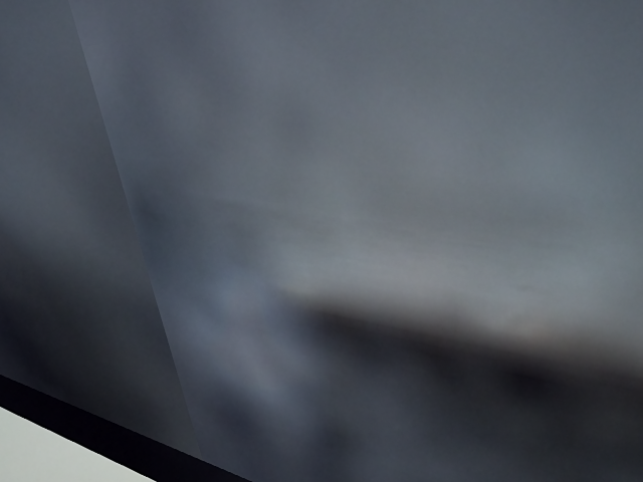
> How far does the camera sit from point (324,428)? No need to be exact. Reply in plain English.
Point (324,428) lies at roughly 116 centimeters from the camera.
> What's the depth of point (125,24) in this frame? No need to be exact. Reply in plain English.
The depth of point (125,24) is 92 centimeters.
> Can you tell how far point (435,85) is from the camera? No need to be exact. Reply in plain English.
The picture puts point (435,85) at a depth of 69 centimeters.
